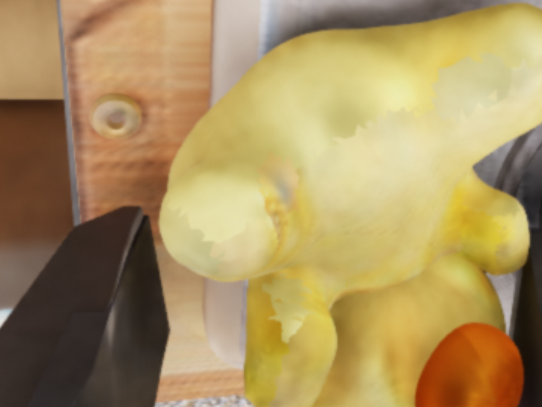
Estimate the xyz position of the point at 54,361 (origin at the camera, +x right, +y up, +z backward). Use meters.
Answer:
(-0.023, -0.017, -0.099)

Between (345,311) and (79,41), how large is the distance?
52mm

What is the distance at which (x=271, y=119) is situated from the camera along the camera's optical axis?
9.7 centimetres

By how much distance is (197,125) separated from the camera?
0.343 ft

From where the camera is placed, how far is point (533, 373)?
11.0 centimetres

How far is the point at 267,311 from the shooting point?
4.15 inches

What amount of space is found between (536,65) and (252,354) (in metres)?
0.047

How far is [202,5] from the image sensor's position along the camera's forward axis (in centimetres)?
12.5

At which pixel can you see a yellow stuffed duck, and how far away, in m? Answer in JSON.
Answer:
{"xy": [372, 374], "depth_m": 0.111}

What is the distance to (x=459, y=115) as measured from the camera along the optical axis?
97 mm

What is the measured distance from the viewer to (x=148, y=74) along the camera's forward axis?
130mm

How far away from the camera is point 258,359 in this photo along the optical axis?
0.107 meters

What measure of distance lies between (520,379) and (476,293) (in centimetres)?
1.3

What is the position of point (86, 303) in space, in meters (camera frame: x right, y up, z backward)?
(-0.022, -0.012, -0.109)
